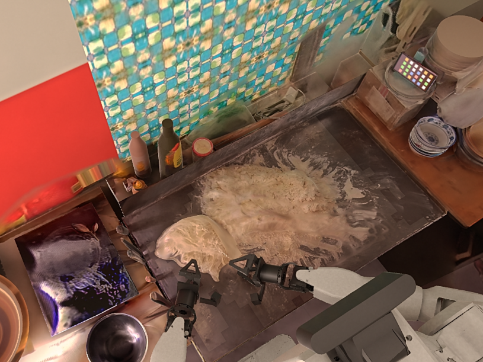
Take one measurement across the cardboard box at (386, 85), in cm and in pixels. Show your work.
Physical size ≈ 25.0 cm
Edge pixels: (373, 67), (410, 119)
Apparent size = √((410 - 373)² + (119 - 67)²) = 64 px
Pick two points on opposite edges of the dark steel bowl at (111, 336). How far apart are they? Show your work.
Physical size ≈ 18.9 cm
Edge pixels: (86, 344), (148, 344)
Apparent size = 148 - 86 = 62 px
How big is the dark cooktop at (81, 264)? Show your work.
Physical size ≈ 29.5 cm
Edge pixels: (33, 288), (116, 248)
Apparent size = √((116 - 33)² + (288 - 248)²) = 92 px
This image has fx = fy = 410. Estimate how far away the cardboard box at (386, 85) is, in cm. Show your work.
Depth = focal length × physical size / apparent size = 410 × 25.0 / 64 = 160.2 cm
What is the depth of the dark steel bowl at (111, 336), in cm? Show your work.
Depth = focal length × physical size / apparent size = 410 × 18.9 / 62 = 125.0 cm
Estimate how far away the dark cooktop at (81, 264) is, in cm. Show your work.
Depth = focal length × physical size / apparent size = 410 × 29.5 / 92 = 131.5 cm
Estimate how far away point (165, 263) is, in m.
1.421
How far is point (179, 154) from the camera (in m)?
1.328
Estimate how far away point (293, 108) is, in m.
1.515
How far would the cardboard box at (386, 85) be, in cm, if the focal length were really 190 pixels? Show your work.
Depth = focal length × physical size / apparent size = 190 × 25.0 / 64 = 74.2 cm
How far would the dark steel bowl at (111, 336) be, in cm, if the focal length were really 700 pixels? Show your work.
Depth = focal length × physical size / apparent size = 700 × 18.9 / 62 = 213.4 cm
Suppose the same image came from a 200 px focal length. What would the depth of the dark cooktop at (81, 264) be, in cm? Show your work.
Depth = focal length × physical size / apparent size = 200 × 29.5 / 92 = 64.1 cm
